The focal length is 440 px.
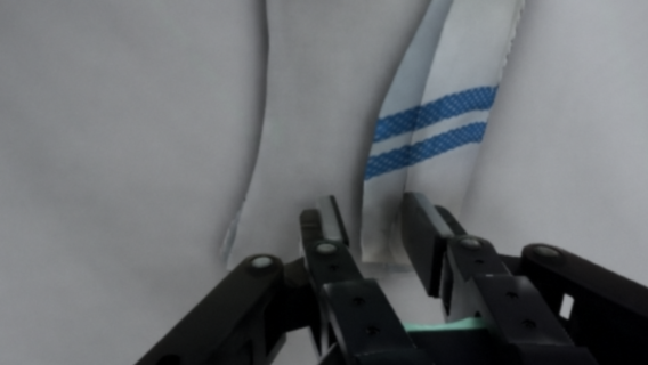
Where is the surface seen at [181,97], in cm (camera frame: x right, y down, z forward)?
(-5.5, -3.3, 16.6)

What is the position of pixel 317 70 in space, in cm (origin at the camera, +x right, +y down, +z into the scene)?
(-0.3, -4.1, 15.9)

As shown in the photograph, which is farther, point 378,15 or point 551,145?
point 551,145

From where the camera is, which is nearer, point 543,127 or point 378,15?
point 378,15

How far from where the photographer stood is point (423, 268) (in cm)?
14.5

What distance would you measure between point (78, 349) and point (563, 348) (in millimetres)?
211

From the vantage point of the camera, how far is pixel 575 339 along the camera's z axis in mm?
112

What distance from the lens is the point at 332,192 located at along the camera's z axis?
0.18m

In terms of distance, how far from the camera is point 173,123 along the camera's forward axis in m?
0.17

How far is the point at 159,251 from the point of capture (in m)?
0.19

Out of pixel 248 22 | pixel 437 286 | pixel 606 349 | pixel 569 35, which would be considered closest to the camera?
pixel 606 349

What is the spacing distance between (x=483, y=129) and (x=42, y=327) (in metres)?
0.21

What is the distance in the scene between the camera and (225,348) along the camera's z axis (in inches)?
3.52

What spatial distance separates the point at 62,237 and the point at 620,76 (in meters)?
0.24

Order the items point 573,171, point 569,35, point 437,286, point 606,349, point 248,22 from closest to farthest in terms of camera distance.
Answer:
point 606,349, point 437,286, point 248,22, point 569,35, point 573,171

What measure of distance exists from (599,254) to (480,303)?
0.540 ft

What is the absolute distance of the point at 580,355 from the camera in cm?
7.7

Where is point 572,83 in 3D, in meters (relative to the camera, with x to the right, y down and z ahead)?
(0.101, -0.041, 0.188)

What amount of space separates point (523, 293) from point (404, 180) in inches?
3.19

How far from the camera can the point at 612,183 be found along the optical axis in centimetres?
21.1

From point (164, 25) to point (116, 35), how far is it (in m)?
0.02

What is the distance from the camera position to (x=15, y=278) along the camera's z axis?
0.608 ft

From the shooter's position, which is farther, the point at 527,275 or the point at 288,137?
the point at 288,137
